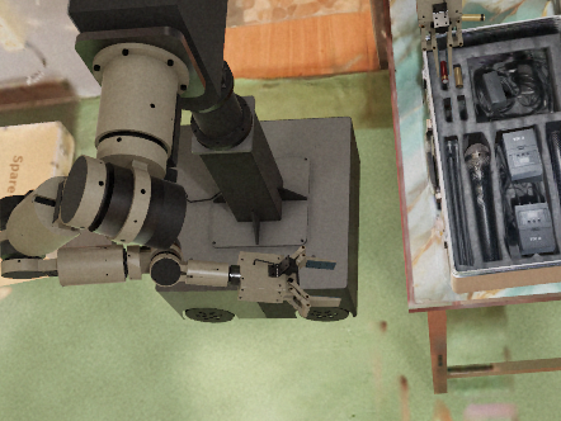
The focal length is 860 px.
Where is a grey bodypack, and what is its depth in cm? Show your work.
Pixel: (527, 151)
Endpoints: (517, 131), (527, 177)
Span in pixels = sqrt((527 - 517)^2 + (177 - 131)^2) = 47 px
True span ≈ 9.2 cm
Distance = focal length * true span / span in pixels = 860 * 9.2 / 47 = 168.3 cm
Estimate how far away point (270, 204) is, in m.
2.148
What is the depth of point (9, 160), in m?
2.610
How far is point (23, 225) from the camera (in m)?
1.372
